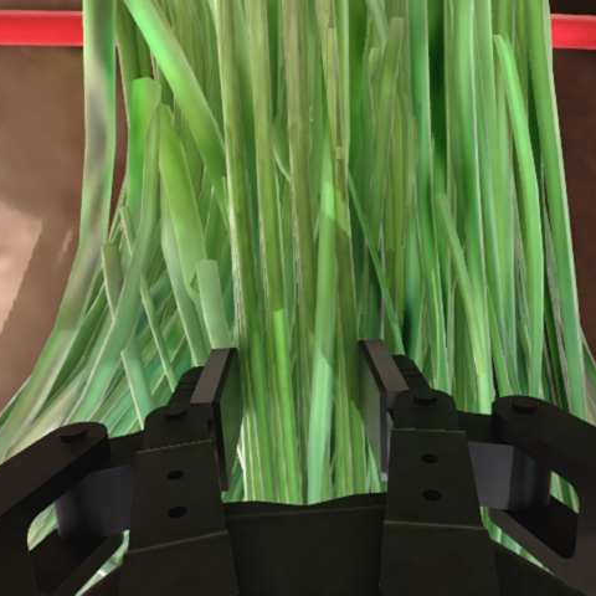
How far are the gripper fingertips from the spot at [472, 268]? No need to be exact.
2in

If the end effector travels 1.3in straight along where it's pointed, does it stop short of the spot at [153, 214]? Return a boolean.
false

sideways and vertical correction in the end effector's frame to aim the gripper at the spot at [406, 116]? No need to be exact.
right: 1in; up: 3in

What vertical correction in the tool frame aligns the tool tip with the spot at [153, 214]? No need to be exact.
up: 2in

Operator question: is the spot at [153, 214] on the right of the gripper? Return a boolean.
false

